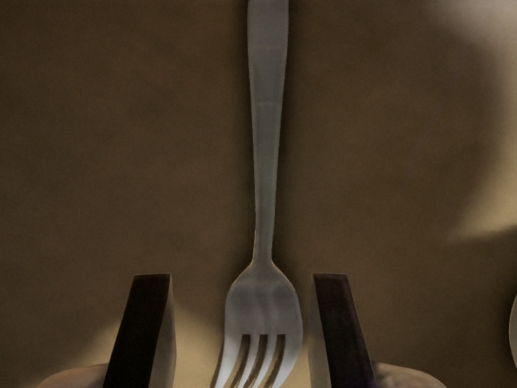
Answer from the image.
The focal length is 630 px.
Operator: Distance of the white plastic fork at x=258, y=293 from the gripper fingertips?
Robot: ~72 mm
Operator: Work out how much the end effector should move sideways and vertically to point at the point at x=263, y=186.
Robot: right 7 mm and up 5 mm
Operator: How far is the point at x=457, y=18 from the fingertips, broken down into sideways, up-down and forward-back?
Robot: right 58 mm, up 50 mm and forward 65 mm
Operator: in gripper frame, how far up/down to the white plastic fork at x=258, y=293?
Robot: down 35 mm
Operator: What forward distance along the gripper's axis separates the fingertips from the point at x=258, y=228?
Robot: ~53 mm
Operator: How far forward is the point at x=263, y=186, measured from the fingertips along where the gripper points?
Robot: ~55 mm
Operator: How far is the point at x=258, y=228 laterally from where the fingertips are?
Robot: right 5 mm
